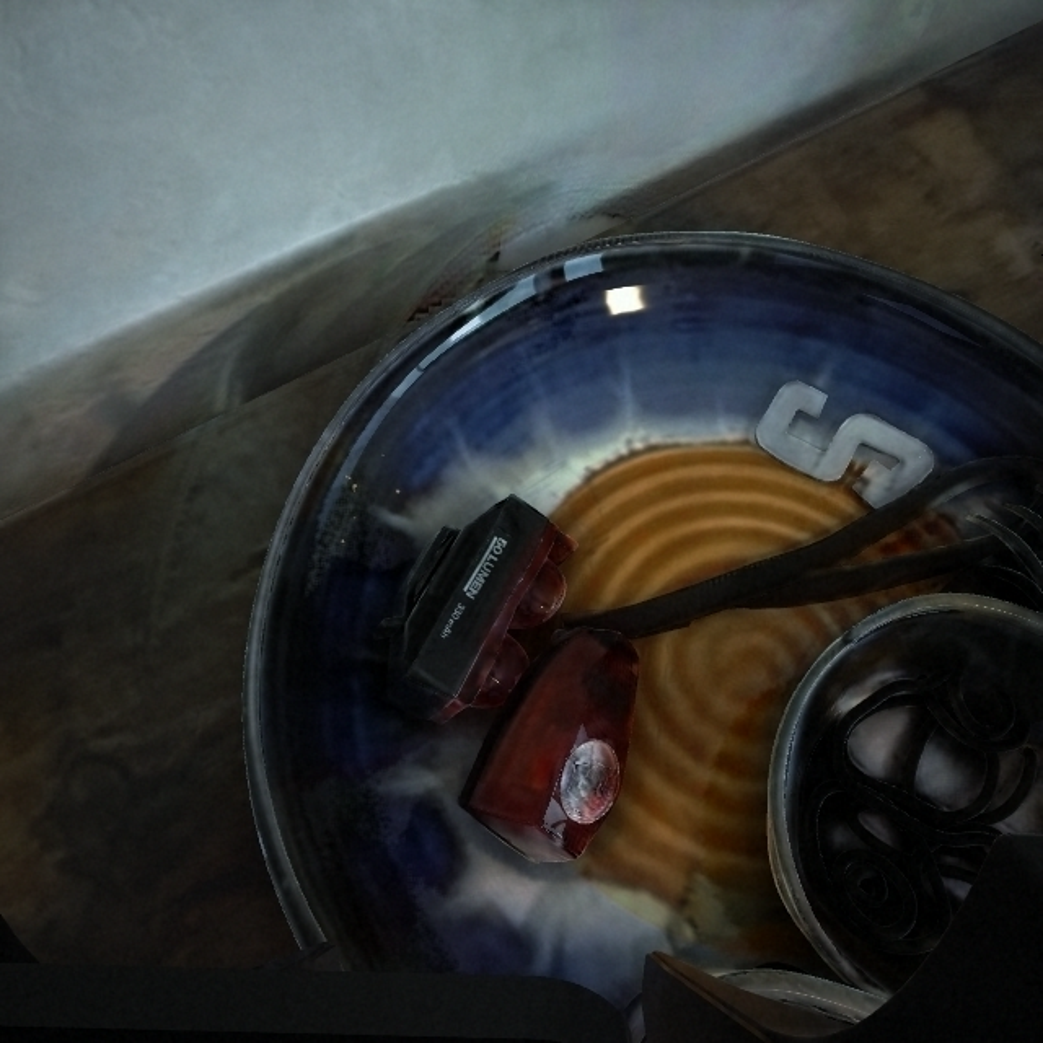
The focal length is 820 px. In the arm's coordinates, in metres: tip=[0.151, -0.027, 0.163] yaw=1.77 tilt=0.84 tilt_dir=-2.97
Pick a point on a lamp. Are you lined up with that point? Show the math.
Lamp: pixel (512, 589)
Going straight down, the gripper lands at: (487, 958)
Error right in the image: about 0.003 m
Error up in the image: about 0.088 m
Image right, in the arm's axes = (cos(yaw), sin(yaw)) = (cos(1.77), sin(1.77)) = (-0.198, 0.980)
Image up, in the arm's axes = (-sin(yaw), cos(yaw)) = (-0.980, -0.198)
Move = error right * image right + error up * image up = 0.003 * (-0.198, 0.980) + 0.088 * (-0.980, -0.198) = (-0.087, -0.014) m
Target = tip + move = (0.151, -0.027) + (-0.087, -0.014) = (0.064, -0.041) m
Length of the move = sqrt((-0.087)^2 + (-0.014)^2) = 0.088 m
Lined up (within 0.02 m)? 0.088 >= 0.02, so no
